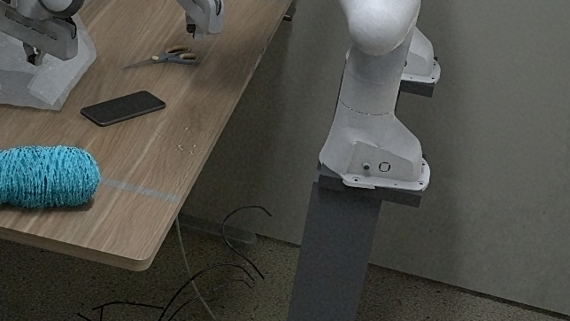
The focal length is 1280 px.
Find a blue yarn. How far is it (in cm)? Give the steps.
Position in the image: (13, 176)
Endpoints: (19, 146), (19, 206)
Span in the image = 206 - 146 = 60 px
Real span ≈ 10.6 cm
Depth = focal length · real span / span in the image = 1280 · 10.6 / 60 = 226.1 cm
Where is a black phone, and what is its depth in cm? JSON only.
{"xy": [123, 112], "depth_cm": 261.0}
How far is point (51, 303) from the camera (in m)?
3.425
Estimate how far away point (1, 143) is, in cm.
244.4
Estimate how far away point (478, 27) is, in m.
3.394
